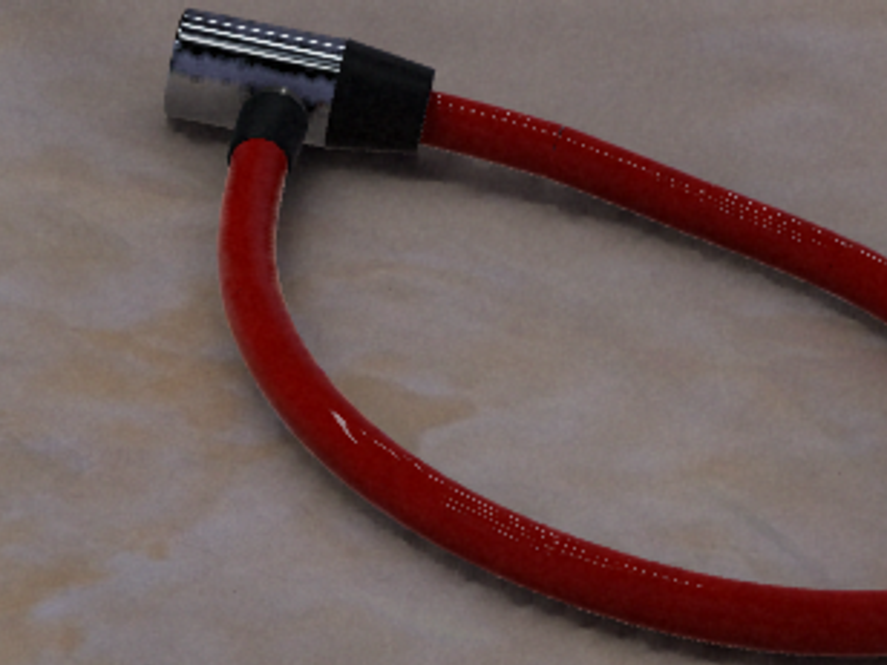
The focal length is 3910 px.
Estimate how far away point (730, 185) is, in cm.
90.2
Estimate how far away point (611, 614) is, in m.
0.726
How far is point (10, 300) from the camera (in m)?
0.812
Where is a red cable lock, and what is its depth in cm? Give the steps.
Position in the image: (243, 53)
Endpoints: (170, 58), (426, 111)
Size in pixels = √((426 - 170)² + (111 - 58)²) = 261 px
Real size ≈ 5.9 cm
Distance = focal length × real size / size in pixels = 3910 × 5.9 / 261 = 88.4 cm
